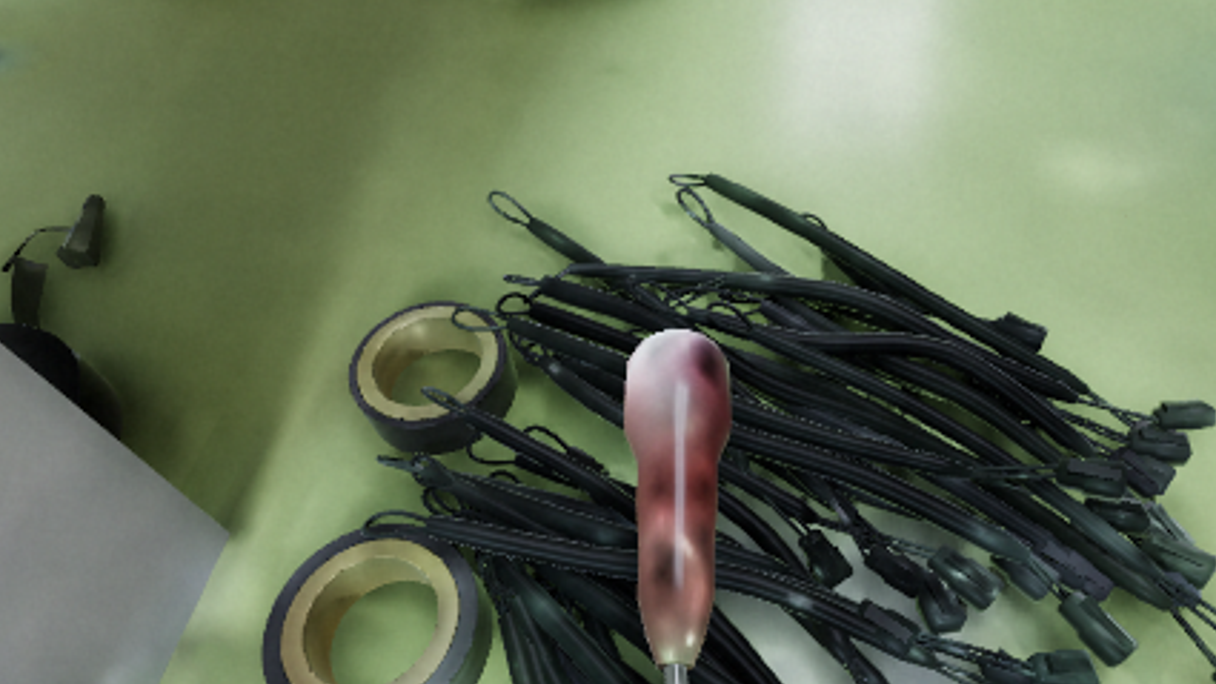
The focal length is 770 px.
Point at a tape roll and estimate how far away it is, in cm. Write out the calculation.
Pixel: (439, 671)
Opposite edges: (275, 603), (482, 672)
Span in pixels = √((482 - 275)² + (672 - 603)²) = 218 px
True span ≈ 5.6 cm
Depth = focal length × true span / span in pixels = 770 × 5.6 / 218 = 19.8 cm
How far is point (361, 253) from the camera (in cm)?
28.8
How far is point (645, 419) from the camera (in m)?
0.165
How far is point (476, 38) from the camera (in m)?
0.365
